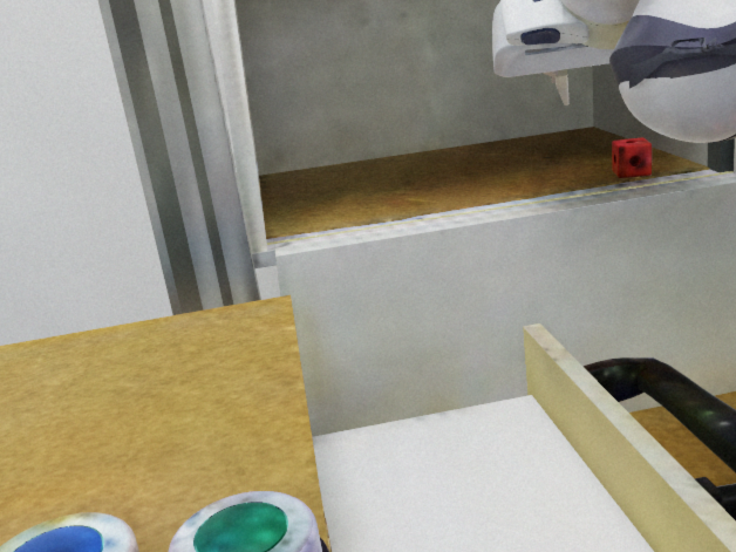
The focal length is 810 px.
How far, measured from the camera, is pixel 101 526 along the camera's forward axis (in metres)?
0.367

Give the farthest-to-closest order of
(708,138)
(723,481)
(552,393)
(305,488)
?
(723,481)
(552,393)
(708,138)
(305,488)

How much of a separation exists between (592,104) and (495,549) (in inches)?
29.35

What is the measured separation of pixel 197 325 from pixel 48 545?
33.2cm

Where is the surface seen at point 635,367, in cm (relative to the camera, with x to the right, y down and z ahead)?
(21.8, 7.4, 65.8)

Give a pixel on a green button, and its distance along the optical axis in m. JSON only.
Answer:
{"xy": [239, 533], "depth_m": 0.349}

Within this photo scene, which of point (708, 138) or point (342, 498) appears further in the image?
point (342, 498)

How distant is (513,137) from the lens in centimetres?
111.2

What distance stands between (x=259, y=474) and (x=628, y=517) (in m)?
0.262

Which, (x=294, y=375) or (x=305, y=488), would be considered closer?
(x=305, y=488)

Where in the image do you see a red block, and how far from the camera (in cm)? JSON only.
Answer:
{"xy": [633, 163], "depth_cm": 84.5}

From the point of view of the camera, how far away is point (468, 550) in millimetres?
542

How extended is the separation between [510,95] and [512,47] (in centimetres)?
44.0

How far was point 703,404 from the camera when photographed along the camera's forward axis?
1.931 feet

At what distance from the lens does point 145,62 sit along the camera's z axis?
65.9 centimetres

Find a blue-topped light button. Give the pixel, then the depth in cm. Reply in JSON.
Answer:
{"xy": [116, 540], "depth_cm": 35.6}

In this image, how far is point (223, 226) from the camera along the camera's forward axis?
2.339 ft

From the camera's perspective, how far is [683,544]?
0.473 metres

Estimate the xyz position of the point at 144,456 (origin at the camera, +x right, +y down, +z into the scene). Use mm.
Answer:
(-136, 110, 493)

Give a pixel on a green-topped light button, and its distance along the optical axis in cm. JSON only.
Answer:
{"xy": [314, 546], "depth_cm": 34.9}

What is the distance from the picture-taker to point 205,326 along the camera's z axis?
2.207 feet
